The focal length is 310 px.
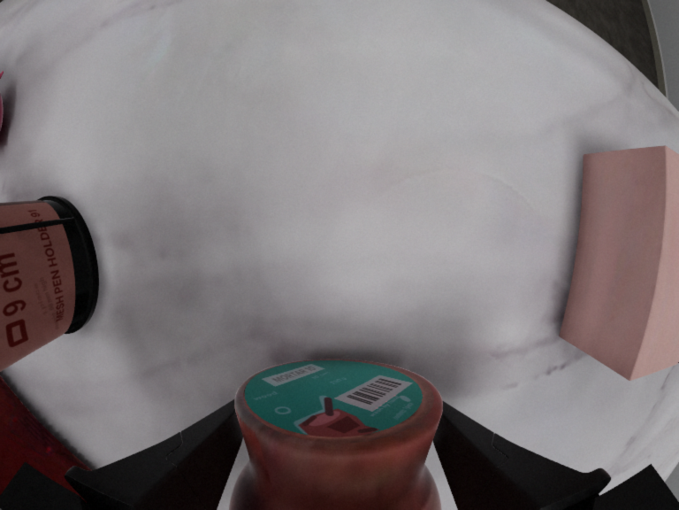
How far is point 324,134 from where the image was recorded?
0.12 m

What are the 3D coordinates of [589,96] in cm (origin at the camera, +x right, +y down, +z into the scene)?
(14.7, -9.3, 11.9)

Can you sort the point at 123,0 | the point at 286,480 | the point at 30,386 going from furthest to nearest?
the point at 30,386 → the point at 123,0 → the point at 286,480

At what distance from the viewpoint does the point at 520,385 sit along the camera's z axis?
0.14 metres

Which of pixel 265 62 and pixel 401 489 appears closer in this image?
pixel 401 489

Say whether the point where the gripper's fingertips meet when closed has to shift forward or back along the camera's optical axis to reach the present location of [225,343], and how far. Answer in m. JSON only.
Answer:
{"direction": "forward", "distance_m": 0.022}

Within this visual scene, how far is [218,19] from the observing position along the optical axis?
0.370 feet

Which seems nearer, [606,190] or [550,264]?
[606,190]

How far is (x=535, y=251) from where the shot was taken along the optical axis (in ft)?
0.43

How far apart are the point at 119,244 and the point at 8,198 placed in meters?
0.13

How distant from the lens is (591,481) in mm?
43

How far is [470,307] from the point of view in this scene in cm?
13.7

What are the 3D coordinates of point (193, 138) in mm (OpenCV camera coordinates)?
(-68, -54, 123)

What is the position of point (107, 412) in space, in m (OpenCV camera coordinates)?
(-0.160, 0.108, 0.147)

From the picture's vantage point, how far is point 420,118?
0.403 feet

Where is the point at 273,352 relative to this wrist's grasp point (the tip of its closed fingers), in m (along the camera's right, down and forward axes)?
(-0.031, -0.017, 0.023)

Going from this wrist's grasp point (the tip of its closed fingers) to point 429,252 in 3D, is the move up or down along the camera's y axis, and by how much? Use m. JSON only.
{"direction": "up", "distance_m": 0.065}

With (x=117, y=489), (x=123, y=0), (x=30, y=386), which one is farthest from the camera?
(x=30, y=386)

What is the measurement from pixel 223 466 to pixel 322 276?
0.09 m

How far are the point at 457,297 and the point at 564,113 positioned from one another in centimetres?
11.8

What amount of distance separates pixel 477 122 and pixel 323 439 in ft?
0.46

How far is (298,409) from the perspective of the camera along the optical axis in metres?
0.09

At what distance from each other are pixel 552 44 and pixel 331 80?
0.434ft

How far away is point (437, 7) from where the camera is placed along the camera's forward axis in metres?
0.11

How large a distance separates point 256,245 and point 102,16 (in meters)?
0.19

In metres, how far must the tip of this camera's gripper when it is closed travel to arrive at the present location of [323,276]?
0.06

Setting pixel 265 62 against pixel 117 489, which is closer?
pixel 117 489
